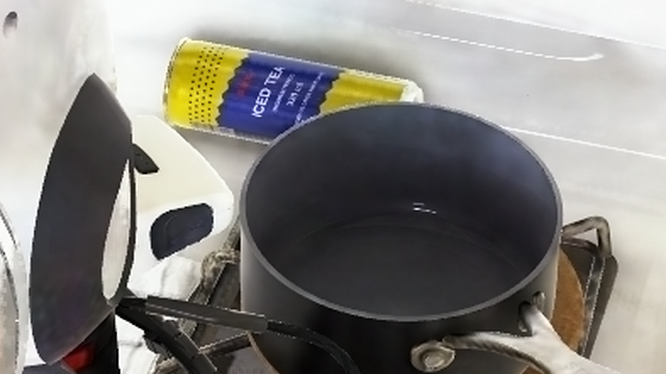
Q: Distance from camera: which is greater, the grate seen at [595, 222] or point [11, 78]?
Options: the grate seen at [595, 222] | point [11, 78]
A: the grate seen at [595, 222]
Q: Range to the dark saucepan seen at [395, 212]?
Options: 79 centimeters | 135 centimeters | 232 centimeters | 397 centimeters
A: 135 centimeters
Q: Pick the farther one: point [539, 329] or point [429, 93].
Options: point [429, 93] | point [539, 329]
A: point [429, 93]
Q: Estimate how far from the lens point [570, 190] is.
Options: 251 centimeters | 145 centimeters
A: 145 centimeters
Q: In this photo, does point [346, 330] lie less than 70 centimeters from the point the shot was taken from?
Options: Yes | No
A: No
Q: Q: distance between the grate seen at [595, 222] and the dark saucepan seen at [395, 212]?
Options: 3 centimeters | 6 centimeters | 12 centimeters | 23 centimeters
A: 12 centimeters
